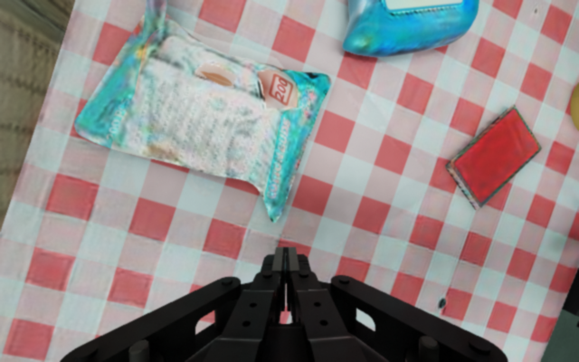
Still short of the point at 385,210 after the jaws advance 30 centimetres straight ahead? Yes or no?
No.

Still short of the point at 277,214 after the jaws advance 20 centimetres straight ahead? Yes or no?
No.

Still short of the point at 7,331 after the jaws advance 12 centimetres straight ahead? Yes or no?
No.

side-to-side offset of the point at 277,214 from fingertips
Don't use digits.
One centimetre left.

